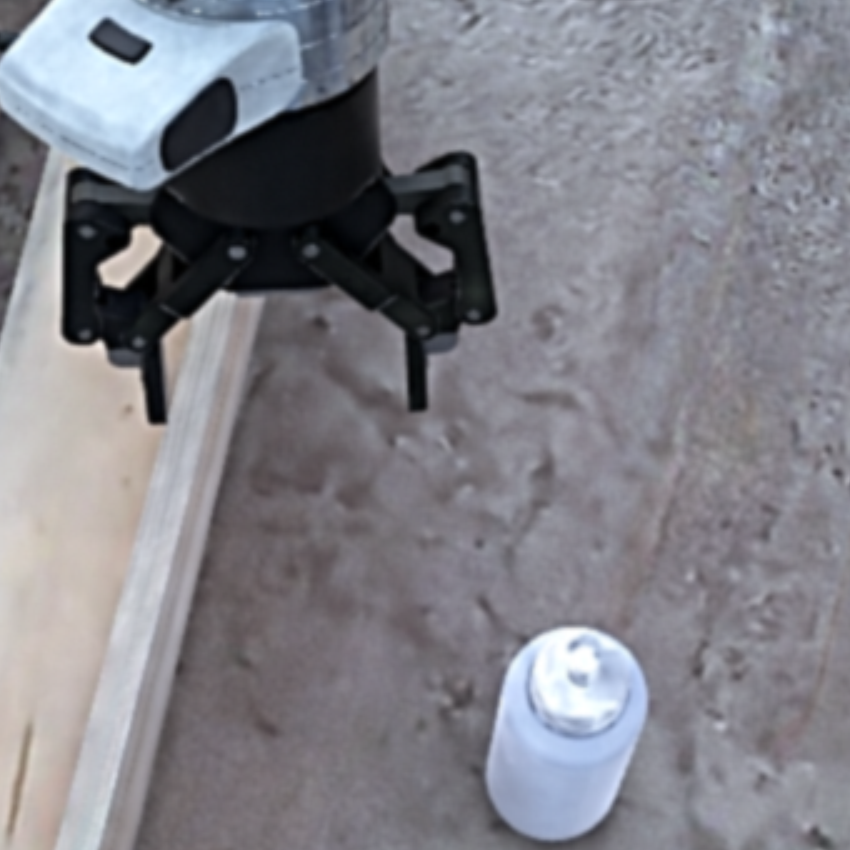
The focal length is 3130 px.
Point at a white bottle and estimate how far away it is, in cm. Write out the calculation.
Position in the image: (536, 803)
Edge pixels: (497, 712), (629, 756)
Apparent span = sqrt((629 - 497)^2 + (756 - 712)^2) = 139 px
True span ≈ 5.3 cm
Distance from the camera = focal length * true span / apparent span = 3130 * 5.3 / 139 = 119.3 cm
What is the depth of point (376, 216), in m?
1.06
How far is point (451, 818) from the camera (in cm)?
130.0
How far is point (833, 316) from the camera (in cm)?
137.5
